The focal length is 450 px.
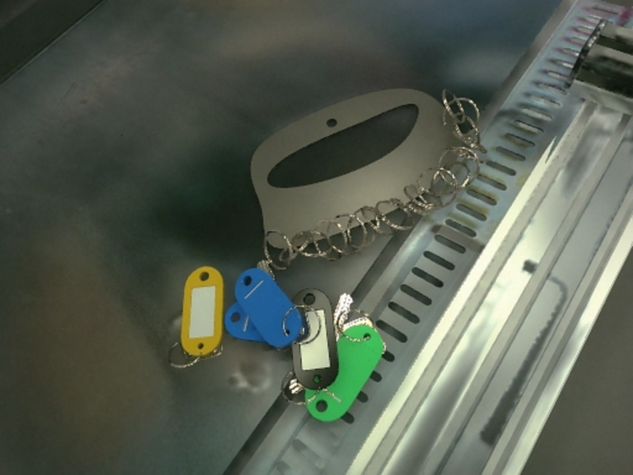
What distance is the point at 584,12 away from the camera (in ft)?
1.002

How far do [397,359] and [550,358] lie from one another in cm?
7.5

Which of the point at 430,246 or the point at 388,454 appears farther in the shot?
the point at 430,246

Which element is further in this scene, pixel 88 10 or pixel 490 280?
pixel 88 10

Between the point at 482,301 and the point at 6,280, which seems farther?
the point at 6,280

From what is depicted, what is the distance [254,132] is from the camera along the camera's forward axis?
29.4 centimetres

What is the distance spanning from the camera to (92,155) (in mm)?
303

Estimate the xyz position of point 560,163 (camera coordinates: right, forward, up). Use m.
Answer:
(0.145, 0.266, 0.044)

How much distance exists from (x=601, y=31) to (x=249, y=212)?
0.225 metres

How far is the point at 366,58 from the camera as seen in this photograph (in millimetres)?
311

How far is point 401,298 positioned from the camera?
0.234m

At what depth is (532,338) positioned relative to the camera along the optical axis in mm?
216

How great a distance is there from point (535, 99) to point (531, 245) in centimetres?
11.2

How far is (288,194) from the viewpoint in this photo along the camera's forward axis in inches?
10.48

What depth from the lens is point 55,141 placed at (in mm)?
313

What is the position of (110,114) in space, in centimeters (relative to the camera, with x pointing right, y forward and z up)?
(-14.6, 31.8, 8.7)

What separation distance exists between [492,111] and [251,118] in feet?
0.591
